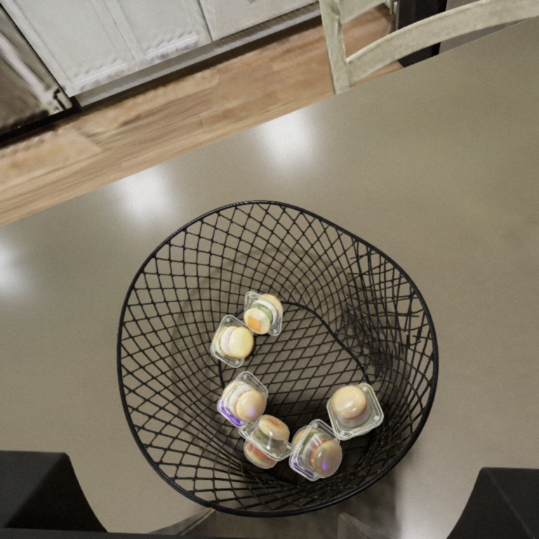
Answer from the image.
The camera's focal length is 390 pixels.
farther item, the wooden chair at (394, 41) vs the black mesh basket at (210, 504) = wooden chair
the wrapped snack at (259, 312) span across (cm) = 3.2
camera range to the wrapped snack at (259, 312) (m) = 0.317
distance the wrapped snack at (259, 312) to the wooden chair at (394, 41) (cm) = 58.4
